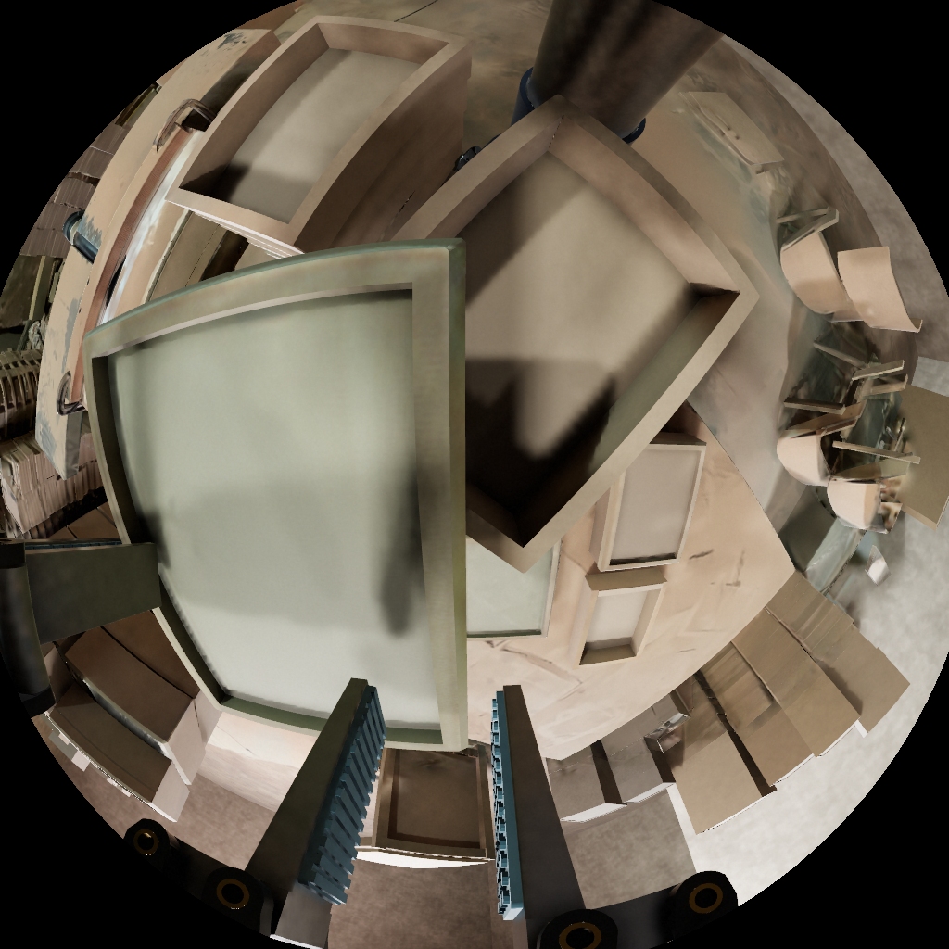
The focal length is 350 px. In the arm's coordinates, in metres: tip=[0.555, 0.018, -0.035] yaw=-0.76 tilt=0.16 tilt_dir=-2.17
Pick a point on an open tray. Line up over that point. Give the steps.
Open tray: at (277, 170)
Going straight down, the gripper lands at: (437, 678)
Gap right in the picture ≈ -0.114 m
Gap up in the picture ≈ 0.236 m
Picture right, in the arm's axes = (cos(yaw), sin(yaw)) = (cos(-0.76), sin(-0.76)) = (0.725, -0.689)
Picture up, in the arm's axes = (-sin(yaw), cos(yaw)) = (0.689, 0.725)
Move = gap right × picture right + gap up × picture up = -0.114 × (0.725, -0.689) + 0.236 × (0.689, 0.725) = (0.080, 0.250) m
Goal = tip + move = (0.555, 0.018) + (0.080, 0.250) = (0.635, 0.268) m
Distance to move = √(0.080² + 0.250²) = 0.262 m
Lined up before moving (within 0.02 m)? 0.262 ≥ 0.02, so no
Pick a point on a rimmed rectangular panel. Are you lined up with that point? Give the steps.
Rimmed rectangular panel: at (234, 419)
Going straight down, the gripper lands at: (437, 678)
Gap right in the picture ≈ -0.050 m
Gap up in the picture ≈ 0.082 m
Picture right, in the arm's axes = (cos(yaw), sin(yaw)) = (cos(-0.76), sin(-0.76)) = (0.725, -0.689)
Picture up, in the arm's axes = (-sin(yaw), cos(yaw)) = (0.689, 0.725)
Move = gap right × picture right + gap up × picture up = -0.050 × (0.725, -0.689) + 0.082 × (0.689, 0.725) = (0.020, 0.094) m
Goal = tip + move = (0.555, 0.018) + (0.020, 0.094) = (0.575, 0.112) m
Distance to move = √(0.020² + 0.094²) = 0.096 m
Lined up (within 0.02 m)? 0.096 ≥ 0.02, so no
